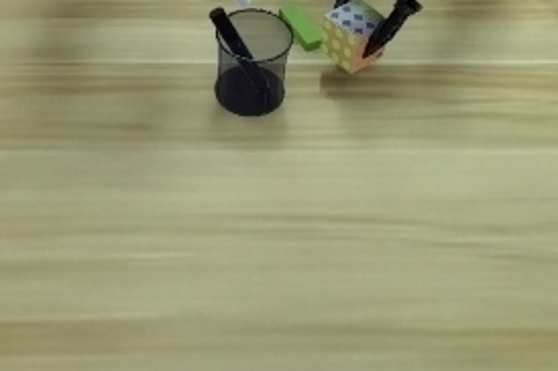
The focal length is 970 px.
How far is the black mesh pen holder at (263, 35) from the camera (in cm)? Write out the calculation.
True span ~ 12.4 cm
Edge pixels: (251, 116), (255, 8)
Apparent span = sqrt((255 - 251)**2 + (116 - 8)**2) = 108 px
Depth = focal length * true span / apparent span = 970 * 12.4 / 108 = 111.4 cm
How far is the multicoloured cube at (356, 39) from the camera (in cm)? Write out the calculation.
True span ~ 7.3 cm
Edge pixels: (339, 8), (369, 62)
Apparent span = sqrt((369 - 339)**2 + (62 - 8)**2) = 62 px
Depth = focal length * true span / apparent span = 970 * 7.3 / 62 = 114.2 cm
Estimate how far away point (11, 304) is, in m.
0.924
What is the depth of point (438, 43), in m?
1.219
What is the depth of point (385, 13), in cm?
125.5
